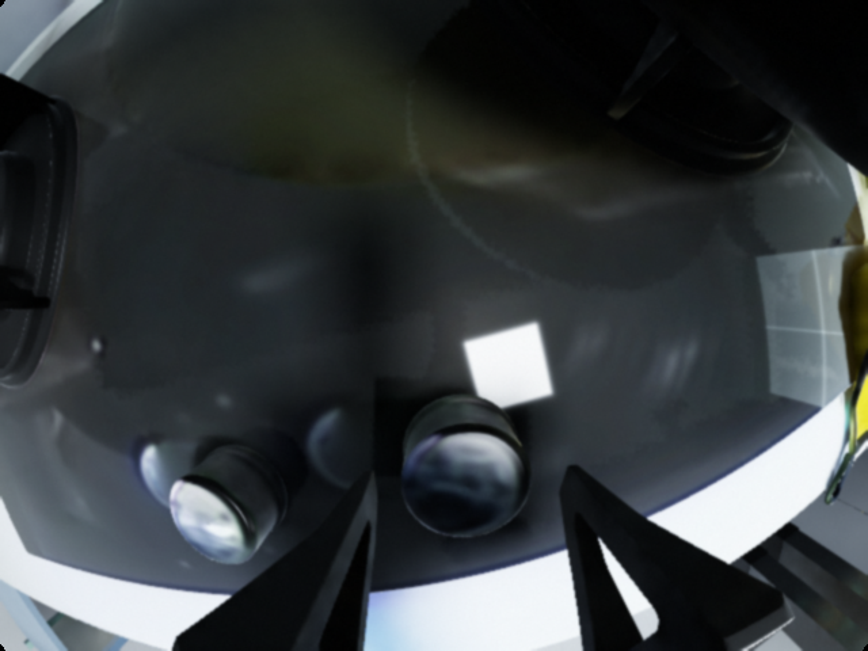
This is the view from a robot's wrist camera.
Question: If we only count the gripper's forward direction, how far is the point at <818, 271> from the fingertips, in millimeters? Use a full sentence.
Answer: Measured along the approach axis, the fingertips are short of the point at <818, 271> by 62 millimeters.

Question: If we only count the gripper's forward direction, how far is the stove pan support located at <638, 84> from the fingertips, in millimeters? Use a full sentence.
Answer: Measured along the approach axis, the fingertips are short of the stove pan support located at <638, 84> by 57 millimeters.

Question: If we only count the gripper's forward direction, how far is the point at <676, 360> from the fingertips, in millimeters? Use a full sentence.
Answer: Measured along the approach axis, the fingertips are short of the point at <676, 360> by 44 millimeters.

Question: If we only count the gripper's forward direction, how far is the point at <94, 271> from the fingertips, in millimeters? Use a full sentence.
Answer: Measured along the approach axis, the fingertips are short of the point at <94, 271> by 61 millimeters.

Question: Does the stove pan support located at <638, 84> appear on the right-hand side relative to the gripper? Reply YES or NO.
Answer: YES

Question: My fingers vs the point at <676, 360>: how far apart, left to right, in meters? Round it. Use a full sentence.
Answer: Measured sideways from the fingers, the position of the point at <676, 360> is 0.10 meters to the right.

